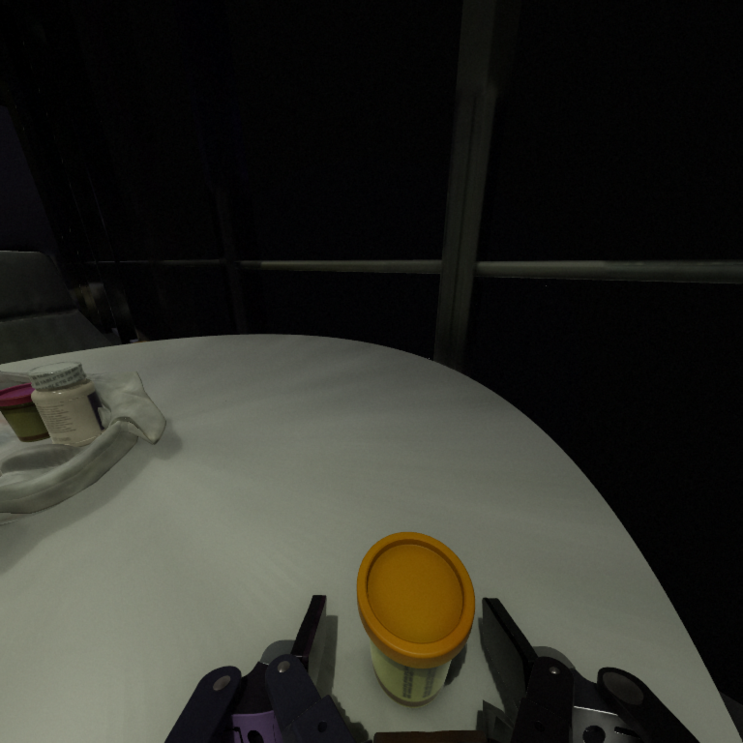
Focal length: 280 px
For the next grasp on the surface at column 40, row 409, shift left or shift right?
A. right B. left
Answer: B
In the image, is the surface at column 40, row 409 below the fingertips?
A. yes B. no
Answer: B
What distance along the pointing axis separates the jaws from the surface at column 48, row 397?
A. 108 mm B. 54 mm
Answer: A
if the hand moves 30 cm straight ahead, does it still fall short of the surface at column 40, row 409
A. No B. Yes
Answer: A
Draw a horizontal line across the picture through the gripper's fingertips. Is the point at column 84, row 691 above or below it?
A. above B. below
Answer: B
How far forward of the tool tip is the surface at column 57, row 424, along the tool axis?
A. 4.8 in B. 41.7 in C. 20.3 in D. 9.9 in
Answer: A
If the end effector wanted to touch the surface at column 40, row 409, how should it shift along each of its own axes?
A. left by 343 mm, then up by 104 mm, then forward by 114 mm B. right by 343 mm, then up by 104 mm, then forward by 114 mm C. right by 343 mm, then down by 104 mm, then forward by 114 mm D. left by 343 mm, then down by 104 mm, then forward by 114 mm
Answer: A
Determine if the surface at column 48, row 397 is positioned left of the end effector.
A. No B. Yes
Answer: B
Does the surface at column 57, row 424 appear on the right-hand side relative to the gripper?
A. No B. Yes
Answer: A
